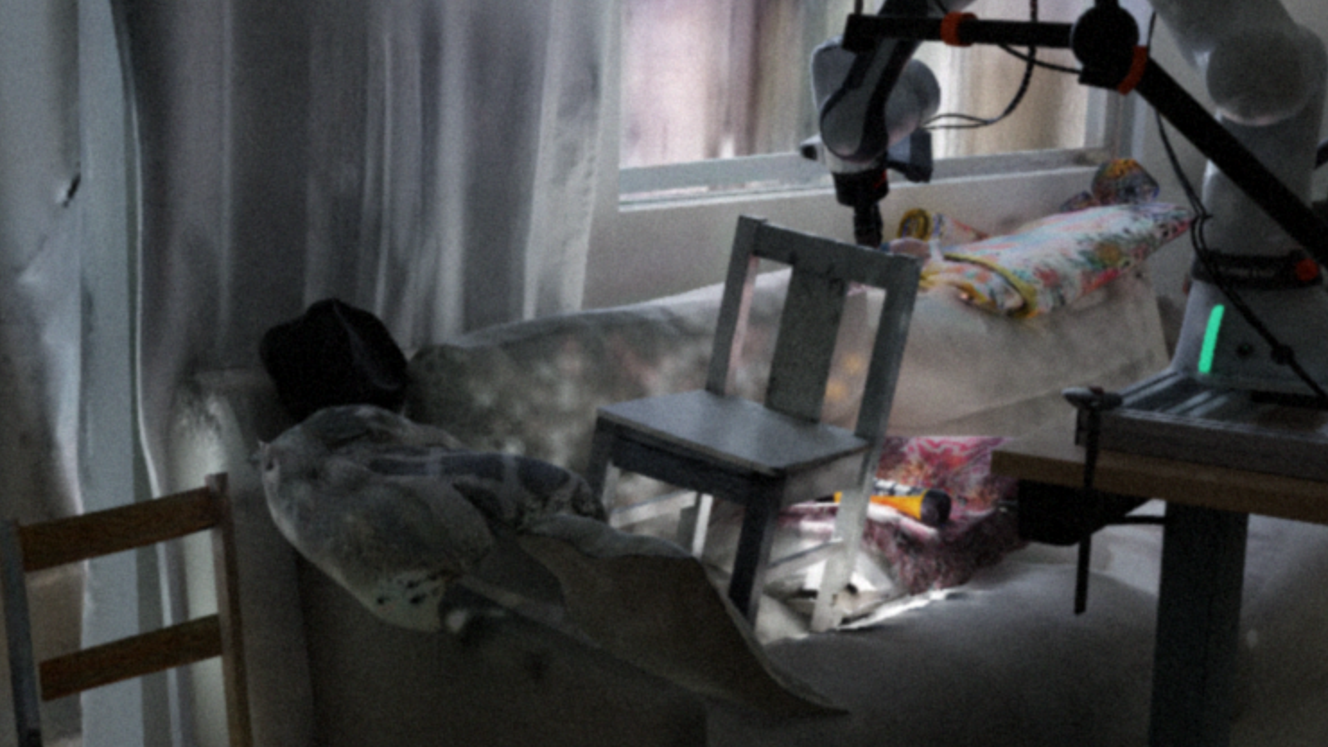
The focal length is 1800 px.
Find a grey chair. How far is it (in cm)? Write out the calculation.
Location: (761, 439)
Edge pixels: (647, 398), (881, 453)
Size in the image = √((881 − 647)² + (453 − 398)²) = 240 px
True size ≈ 30.8 cm
Depth = focal length × true size ÷ size in the image = 1800 × 30.8 ÷ 240 = 231.0 cm
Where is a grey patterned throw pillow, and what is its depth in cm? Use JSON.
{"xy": [381, 537], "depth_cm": 195.3}
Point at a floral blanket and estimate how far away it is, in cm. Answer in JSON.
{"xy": [1072, 257], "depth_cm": 331.1}
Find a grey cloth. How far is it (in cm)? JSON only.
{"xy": [621, 607], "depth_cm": 193.6}
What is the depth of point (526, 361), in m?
2.448
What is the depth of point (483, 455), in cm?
208.7
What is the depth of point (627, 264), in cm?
300.0
